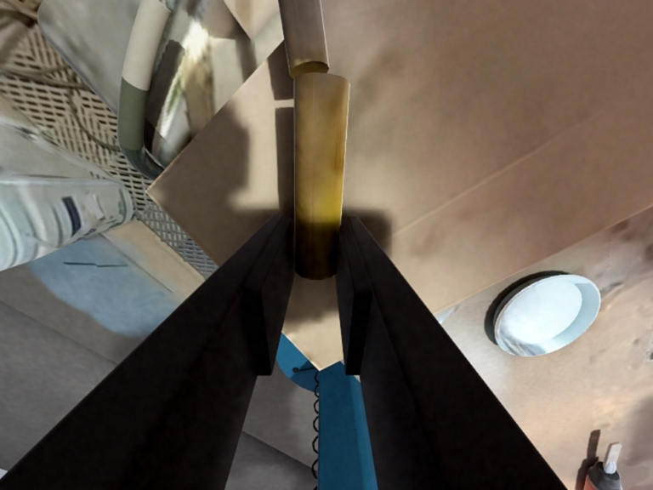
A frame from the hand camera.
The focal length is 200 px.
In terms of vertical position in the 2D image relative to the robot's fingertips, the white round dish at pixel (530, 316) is further down.
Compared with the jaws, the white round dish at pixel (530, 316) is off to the right.
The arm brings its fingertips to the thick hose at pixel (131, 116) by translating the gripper 94 millimetres left, 48 millimetres up and 54 millimetres forward.
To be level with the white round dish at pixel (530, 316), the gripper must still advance 68 millimetres.
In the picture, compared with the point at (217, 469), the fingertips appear higher.
